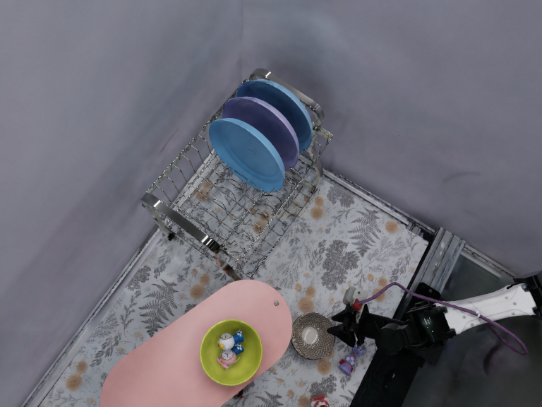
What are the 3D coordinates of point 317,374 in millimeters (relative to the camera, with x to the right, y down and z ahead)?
(131, 474, 1142)

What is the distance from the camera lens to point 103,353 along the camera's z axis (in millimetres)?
1113

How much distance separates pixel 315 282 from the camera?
1217 millimetres

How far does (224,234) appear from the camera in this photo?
48.73 inches

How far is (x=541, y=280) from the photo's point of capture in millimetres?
879

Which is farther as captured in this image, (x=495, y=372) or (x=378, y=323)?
(x=495, y=372)

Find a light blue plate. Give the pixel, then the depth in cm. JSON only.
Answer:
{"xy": [241, 145], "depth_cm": 89.1}

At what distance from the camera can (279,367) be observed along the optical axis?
3.737 feet

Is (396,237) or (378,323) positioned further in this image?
(396,237)

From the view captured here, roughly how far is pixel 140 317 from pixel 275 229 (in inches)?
18.08

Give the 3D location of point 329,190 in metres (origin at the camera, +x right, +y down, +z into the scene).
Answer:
(0.188, -0.042, 1.308)

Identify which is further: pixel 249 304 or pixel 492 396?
pixel 492 396

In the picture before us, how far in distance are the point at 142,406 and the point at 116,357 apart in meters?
0.399

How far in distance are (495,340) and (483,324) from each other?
54 mm

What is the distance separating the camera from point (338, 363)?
115.4 centimetres

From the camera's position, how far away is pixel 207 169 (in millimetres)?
1312

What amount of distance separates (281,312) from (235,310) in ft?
0.308

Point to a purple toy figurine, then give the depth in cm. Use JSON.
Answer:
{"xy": [345, 364], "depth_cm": 112.9}

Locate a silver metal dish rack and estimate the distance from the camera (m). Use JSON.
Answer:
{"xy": [163, 208], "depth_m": 0.814}

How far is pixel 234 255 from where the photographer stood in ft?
4.007
